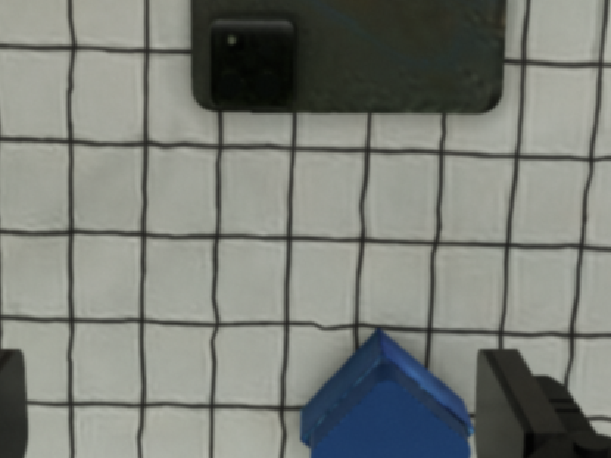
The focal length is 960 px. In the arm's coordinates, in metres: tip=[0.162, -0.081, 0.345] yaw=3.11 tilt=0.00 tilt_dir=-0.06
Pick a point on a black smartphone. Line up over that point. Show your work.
Black smartphone: pixel (321, 55)
Spot straight below the gripper: (278, 136)
Gap right in the picture ≈ 0.022 m
Gap up in the picture ≈ 0.041 m
Picture right, in the arm's axes = (cos(yaw), sin(yaw)) = (cos(3.11), sin(3.11)) = (-1.000, 0.032)
Picture up, in the arm's axes = (-sin(yaw), cos(yaw)) = (-0.032, -1.000)
Move = gap right * picture right + gap up * picture up = 0.022 * (-1.000, 0.032) + 0.041 * (-0.032, -1.000) = (-0.023, -0.040) m
Target = tip + move = (0.162, -0.081) + (-0.023, -0.040) = (0.139, -0.121) m
Length of the move = sqrt((-0.023)^2 + (-0.040)^2) = 0.046 m
Lined up already (within 0.02 m)? 0.046 >= 0.02, so no
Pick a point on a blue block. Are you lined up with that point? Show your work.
Blue block: pixel (390, 432)
Spot straight below the gripper: (278, 136)
Gap right in the picture ≈ 0.054 m
Gap up in the picture ≈ -0.134 m
Picture right, in the arm's axes = (cos(yaw), sin(yaw)) = (cos(3.11), sin(3.11)) = (-1.000, 0.032)
Picture up, in the arm's axes = (-sin(yaw), cos(yaw)) = (-0.032, -1.000)
Move = gap right * picture right + gap up * picture up = 0.054 * (-1.000, 0.032) + (-0.134) * (-0.032, -1.000) = (-0.050, 0.136) m
Target = tip + move = (0.162, -0.081) + (-0.050, 0.136) = (0.112, 0.055) m
Length of the move = sqrt((-0.050)^2 + 0.136^2) = 0.145 m
Lined up (within 0.02 m)? 0.145 >= 0.02, so no
